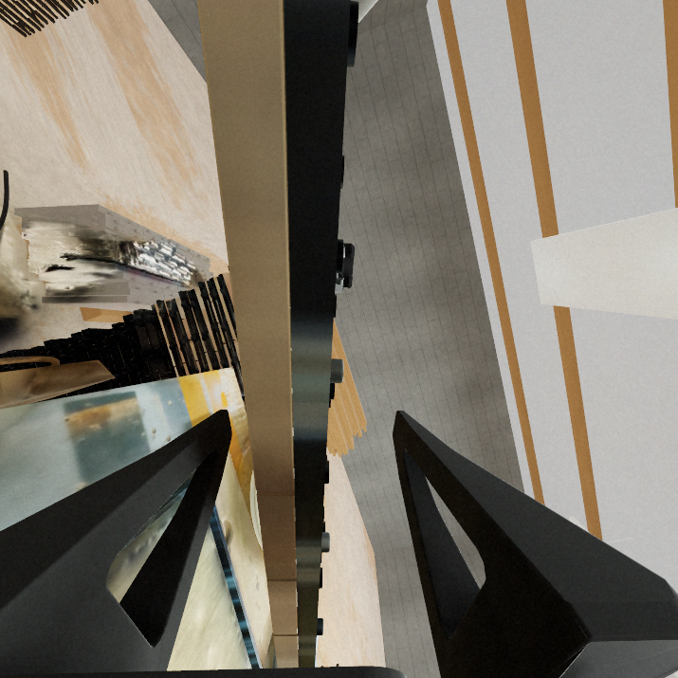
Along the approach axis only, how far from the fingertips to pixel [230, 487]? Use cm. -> 18.6 centimeters
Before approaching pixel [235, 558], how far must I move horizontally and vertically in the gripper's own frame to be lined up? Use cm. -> left: 12.5 centimeters; down: 36.4 centimeters
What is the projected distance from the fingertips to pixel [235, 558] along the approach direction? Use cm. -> 11.7 centimeters
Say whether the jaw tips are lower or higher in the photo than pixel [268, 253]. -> lower
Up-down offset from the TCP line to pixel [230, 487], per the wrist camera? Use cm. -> down: 31.0 centimeters
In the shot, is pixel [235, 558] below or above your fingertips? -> below
